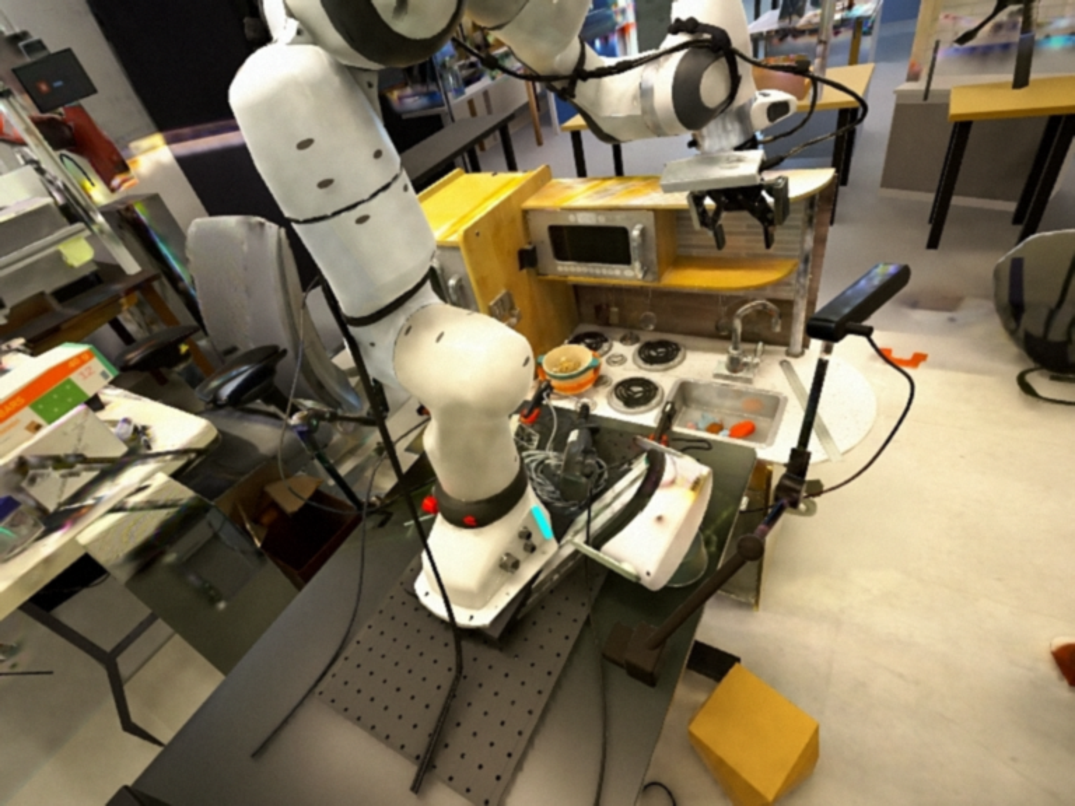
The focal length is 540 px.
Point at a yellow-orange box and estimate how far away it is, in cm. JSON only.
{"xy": [777, 752], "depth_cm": 101.9}
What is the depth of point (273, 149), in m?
0.401
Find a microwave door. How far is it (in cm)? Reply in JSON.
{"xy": [629, 246], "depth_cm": 117.8}
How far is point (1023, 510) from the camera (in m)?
1.467
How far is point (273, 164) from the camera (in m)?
0.409
